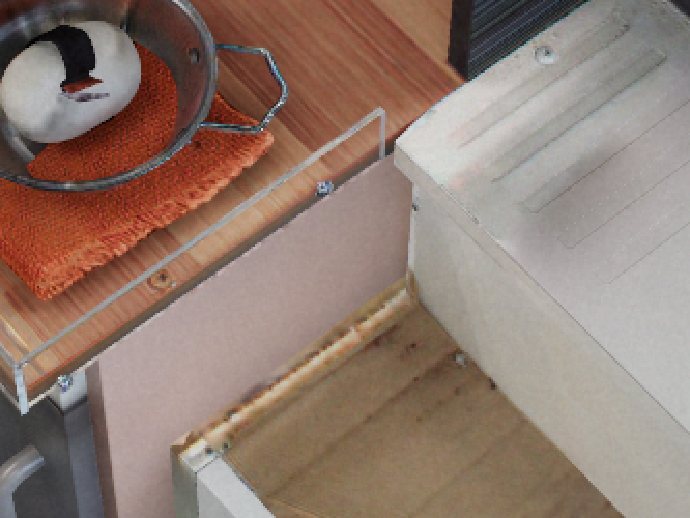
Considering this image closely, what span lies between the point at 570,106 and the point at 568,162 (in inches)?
0.98

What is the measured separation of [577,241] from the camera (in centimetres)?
96.6

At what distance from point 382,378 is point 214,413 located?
0.224 feet

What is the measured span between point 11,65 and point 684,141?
0.245 m

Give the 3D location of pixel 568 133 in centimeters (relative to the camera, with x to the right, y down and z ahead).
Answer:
(8.1, -4.6, 98.9)

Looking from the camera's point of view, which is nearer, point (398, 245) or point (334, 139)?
point (334, 139)

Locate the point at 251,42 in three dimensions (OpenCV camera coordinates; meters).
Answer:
(-0.035, -0.081, 1.007)

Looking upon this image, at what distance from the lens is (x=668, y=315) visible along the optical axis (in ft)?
3.117

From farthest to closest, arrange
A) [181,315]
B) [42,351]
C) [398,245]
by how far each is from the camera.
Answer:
[398,245], [181,315], [42,351]

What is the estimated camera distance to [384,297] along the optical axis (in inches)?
42.96

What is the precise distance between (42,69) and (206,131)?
0.064 metres

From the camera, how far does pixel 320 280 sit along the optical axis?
1044mm

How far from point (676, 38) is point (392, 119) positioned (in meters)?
0.112

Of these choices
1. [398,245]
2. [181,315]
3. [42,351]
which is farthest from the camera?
[398,245]

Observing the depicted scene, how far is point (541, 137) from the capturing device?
0.988m

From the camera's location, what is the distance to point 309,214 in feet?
3.265

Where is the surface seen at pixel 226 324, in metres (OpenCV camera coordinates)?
(-0.044, 0.024, 1.013)

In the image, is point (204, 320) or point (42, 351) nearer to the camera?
point (42, 351)

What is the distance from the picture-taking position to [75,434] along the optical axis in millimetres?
1012

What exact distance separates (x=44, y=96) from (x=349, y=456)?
0.667ft

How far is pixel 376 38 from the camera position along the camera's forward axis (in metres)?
1.009

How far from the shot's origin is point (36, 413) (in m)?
1.025

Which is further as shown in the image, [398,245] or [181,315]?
[398,245]
